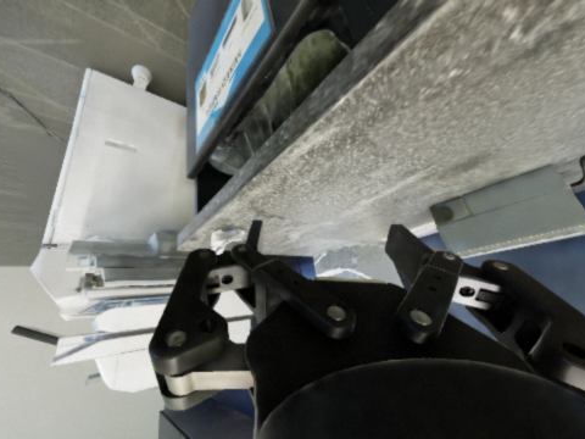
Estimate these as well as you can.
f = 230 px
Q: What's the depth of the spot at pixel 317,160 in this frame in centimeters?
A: Maybe 25.9 cm.
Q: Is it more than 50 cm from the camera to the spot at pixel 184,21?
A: yes
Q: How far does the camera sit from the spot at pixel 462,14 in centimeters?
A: I'd say 15.1 cm.
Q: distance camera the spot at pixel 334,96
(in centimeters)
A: About 19.5 cm from the camera.
